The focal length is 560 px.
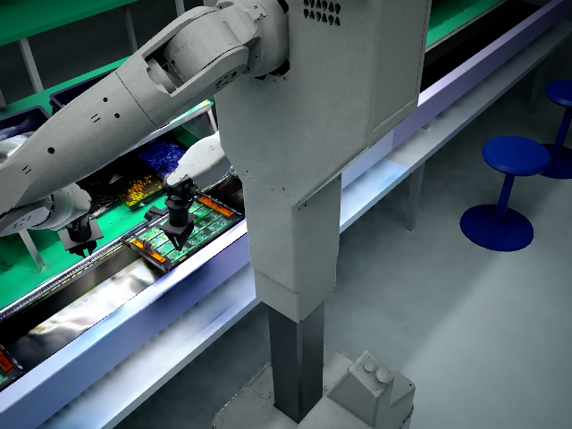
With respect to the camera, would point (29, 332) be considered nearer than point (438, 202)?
Yes

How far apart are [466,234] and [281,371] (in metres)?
1.547

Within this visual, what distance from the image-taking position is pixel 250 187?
1255 millimetres

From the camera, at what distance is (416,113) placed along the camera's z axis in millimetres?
2344

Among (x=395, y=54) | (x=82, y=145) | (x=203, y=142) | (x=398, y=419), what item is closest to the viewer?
(x=82, y=145)

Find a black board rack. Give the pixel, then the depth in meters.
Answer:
(210, 203), 1.851 meters

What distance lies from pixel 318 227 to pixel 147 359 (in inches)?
26.15

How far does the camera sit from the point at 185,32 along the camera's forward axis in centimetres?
86.5

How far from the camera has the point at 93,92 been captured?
2.862 feet

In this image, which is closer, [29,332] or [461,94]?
[29,332]

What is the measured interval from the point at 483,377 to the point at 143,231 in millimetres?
1443

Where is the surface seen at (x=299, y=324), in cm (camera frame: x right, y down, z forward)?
(3.7, 29.6, 149.5)

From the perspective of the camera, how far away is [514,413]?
2.087 metres

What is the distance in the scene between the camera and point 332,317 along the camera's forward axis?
2.472 m

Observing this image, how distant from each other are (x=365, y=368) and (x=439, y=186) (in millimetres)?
1950

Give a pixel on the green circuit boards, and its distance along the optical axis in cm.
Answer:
(171, 256), 166.8 cm

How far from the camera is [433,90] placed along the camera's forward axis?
244.4 centimetres

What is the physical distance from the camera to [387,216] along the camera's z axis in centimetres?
300.9

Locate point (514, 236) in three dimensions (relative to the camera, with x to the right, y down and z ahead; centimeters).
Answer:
(115.5, 11.1, 282.1)
